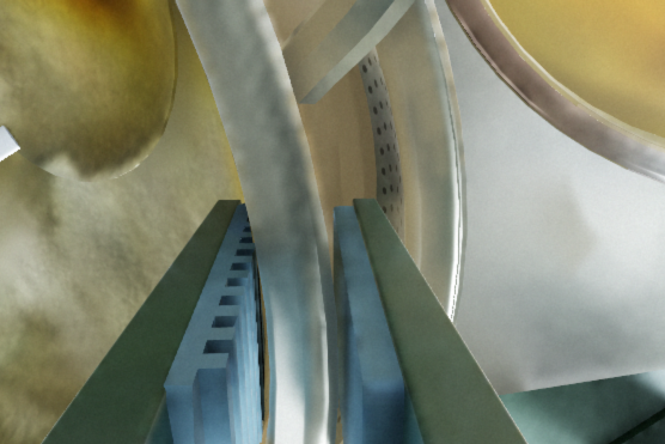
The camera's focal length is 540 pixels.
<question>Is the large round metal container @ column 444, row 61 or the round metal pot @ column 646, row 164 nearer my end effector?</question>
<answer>large round metal container</answer>
